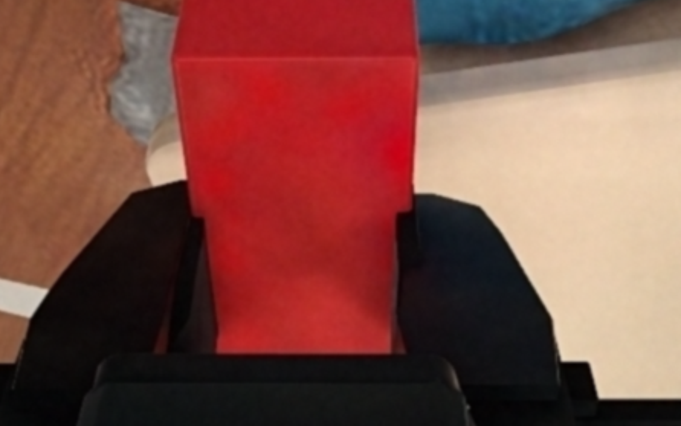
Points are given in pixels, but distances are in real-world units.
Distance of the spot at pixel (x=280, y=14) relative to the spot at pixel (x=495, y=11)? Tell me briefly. Just about 10.8 centimetres.
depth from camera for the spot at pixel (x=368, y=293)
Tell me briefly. I'd say 14.7 centimetres.
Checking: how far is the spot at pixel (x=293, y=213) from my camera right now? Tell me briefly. Maybe 13.6 centimetres.
